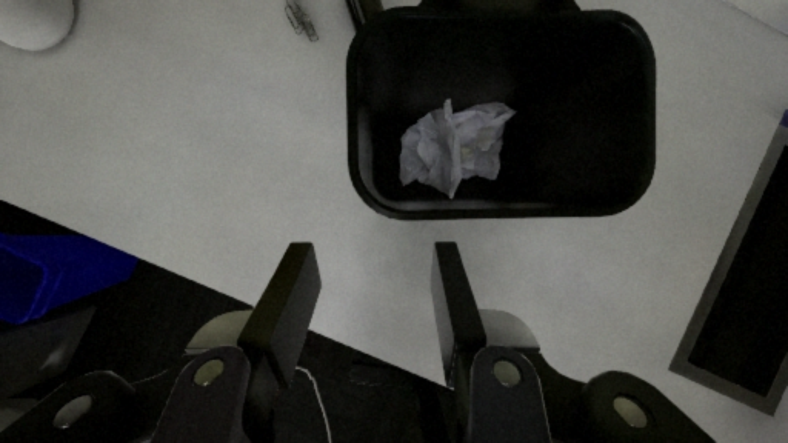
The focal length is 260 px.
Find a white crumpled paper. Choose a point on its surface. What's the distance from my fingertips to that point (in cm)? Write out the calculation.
Where the fingertips would meet: pixel (375, 262), depth ≈ 9.4 cm
White crumpled paper: pixel (434, 168), depth ≈ 27.2 cm
Ahead = object depth − fingertip depth = 27.2 − 9.4 = 17.8 cm
Right of the fingertips ≈ 4.9 cm
Down from the fingertips ≈ -7.0 cm
Total distance = √(ahead² + right² + down²) = √(17.8² + 4.9² + (-7.0)²) = 19.7 cm
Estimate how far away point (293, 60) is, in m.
0.312
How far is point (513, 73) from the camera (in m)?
0.212
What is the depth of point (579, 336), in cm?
33.7
